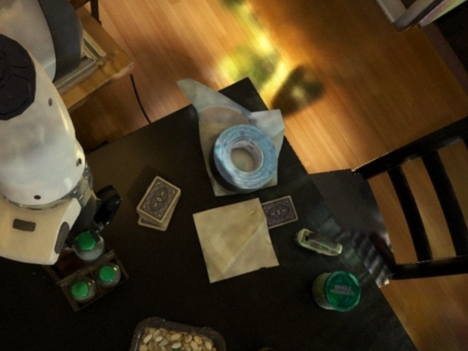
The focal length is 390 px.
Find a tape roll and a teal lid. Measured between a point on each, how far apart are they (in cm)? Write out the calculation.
Tape roll: pixel (238, 133), depth ≈ 90.6 cm
Teal lid: pixel (339, 295), depth ≈ 87.4 cm
Offset across the image ≈ 42.9 cm
Depth offset = 90.6 − 87.4 = 3.2 cm
Distance = √(offset across the image² + depth offset²) = √(42.9² + 3.2²) = 43.0 cm
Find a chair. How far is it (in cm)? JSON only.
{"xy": [370, 244], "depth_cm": 132.0}
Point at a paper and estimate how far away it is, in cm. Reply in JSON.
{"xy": [222, 109], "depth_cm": 94.8}
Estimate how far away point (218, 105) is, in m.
0.95
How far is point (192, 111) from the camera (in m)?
0.94
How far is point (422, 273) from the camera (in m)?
1.22
